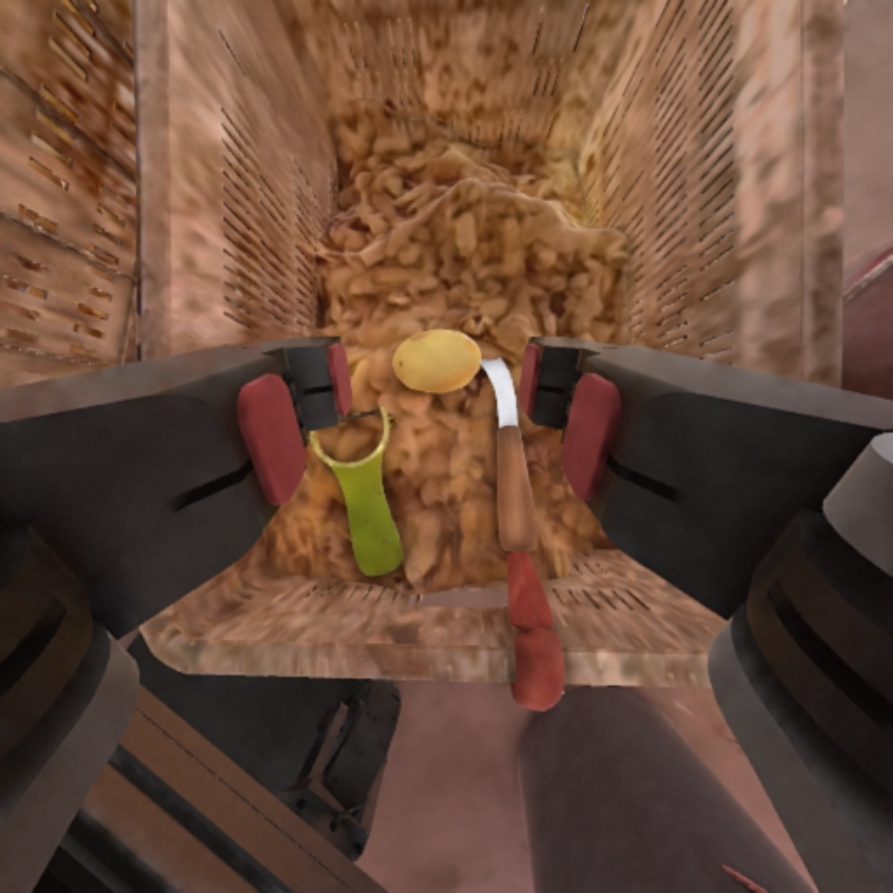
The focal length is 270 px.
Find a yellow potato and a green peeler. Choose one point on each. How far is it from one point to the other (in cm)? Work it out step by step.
Yellow potato: at (445, 370), depth ≈ 19.9 cm
Green peeler: at (368, 522), depth ≈ 19.1 cm
Gap in the image plane ≈ 12.1 cm
Depth gap = 19.9 − 19.1 = 0.8 cm
Distance = √(gap in the image plane² + depth gap²) = √(12.1² + 0.8²) = 12.1 cm
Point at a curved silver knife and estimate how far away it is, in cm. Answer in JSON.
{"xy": [513, 508], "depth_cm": 19.5}
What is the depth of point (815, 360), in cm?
13.3
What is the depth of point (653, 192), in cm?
23.2
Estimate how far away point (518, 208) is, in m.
0.268
